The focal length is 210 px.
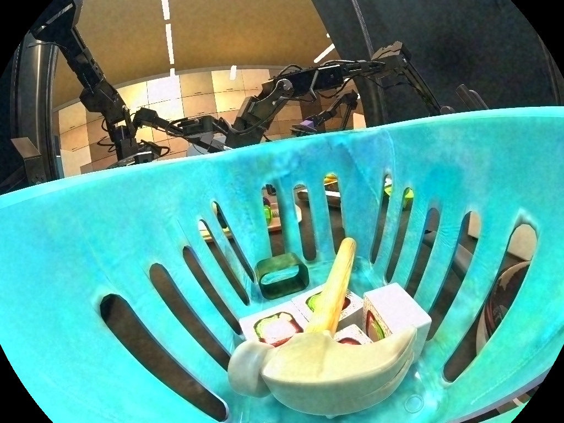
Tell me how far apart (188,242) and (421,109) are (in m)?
0.934

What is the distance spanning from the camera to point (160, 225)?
0.099 meters

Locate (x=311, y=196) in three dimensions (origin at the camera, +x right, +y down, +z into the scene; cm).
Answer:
(2.9, -1.5, 20.8)

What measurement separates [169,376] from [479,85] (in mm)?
1023

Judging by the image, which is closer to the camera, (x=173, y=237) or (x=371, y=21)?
(x=173, y=237)

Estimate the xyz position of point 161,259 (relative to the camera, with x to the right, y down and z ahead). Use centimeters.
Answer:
(-5.8, 2.3, 9.0)

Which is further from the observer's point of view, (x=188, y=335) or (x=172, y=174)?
(x=172, y=174)

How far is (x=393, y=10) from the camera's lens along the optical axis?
53.7 cm

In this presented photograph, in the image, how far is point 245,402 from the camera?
0.269 feet

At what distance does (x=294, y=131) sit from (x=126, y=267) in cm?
89.6

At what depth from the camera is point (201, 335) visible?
14.1 centimetres

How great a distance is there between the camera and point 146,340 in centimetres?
13.2

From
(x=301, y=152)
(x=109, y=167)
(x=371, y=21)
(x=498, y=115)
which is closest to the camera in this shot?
(x=498, y=115)

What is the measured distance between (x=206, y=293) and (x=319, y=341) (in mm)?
159

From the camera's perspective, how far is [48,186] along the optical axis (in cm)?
3.9

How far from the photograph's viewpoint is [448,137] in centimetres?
8.8

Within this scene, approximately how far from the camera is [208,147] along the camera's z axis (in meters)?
0.636

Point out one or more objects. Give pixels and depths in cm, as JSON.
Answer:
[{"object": "green band", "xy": [293, 285], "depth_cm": 18.5}, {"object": "hammer", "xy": [307, 383], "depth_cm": 5.2}]
